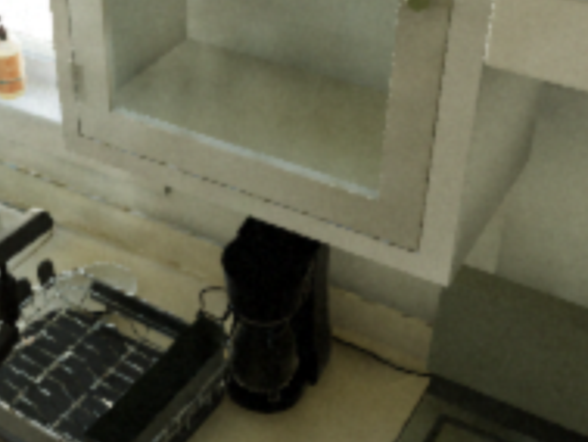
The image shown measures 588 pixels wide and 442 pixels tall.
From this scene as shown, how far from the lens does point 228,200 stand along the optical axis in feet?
4.804

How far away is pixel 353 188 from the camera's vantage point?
135.4cm

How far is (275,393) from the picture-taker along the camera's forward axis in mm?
1716

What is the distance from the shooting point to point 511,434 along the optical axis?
1.786m

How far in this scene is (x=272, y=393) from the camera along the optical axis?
171.8 cm

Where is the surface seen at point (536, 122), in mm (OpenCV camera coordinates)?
(349, -144, 1551)

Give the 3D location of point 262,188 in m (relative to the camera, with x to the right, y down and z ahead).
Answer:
(-0.044, -0.045, 1.419)

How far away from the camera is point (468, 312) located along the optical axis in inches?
66.50

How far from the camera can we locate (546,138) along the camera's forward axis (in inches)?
61.32

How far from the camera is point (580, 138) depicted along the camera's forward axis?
60.32 inches

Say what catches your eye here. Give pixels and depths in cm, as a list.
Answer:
- dish rack (141, 309): 183.5 cm
- orange soap bottle (10, 54): 200.6 cm
